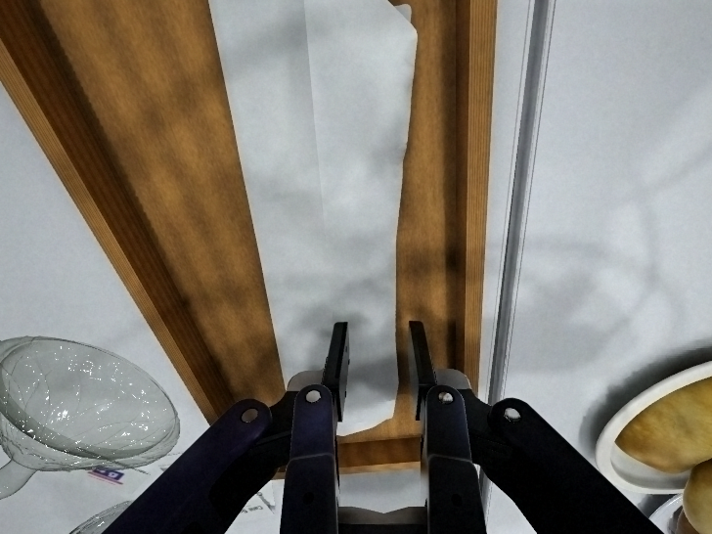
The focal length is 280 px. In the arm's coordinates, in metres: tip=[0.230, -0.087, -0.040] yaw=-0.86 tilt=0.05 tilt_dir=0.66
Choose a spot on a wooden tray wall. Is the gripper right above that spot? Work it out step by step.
Wooden tray wall: at (77, 167)
Going straight down, the gripper lands at: (378, 320)
Error right in the image ≈ -0.112 m
Error up in the image ≈ 0.077 m
Image right, in the arm's axes = (cos(yaw), sin(yaw)) = (cos(-0.86), sin(-0.86)) = (0.652, -0.758)
Image up, in the arm's axes = (-sin(yaw), cos(yaw)) = (0.758, 0.652)
Move = error right · image right + error up · image up = -0.112 · (0.652, -0.758) + 0.077 · (0.758, 0.652) = (-0.015, 0.135) m
Target = tip + move = (0.230, -0.087) + (-0.015, 0.135) = (0.215, 0.048) m
Length of the move = √((-0.015)² + 0.135²) = 0.136 m
Lined up (within 0.02 m)? 0.136 ≥ 0.02, so no
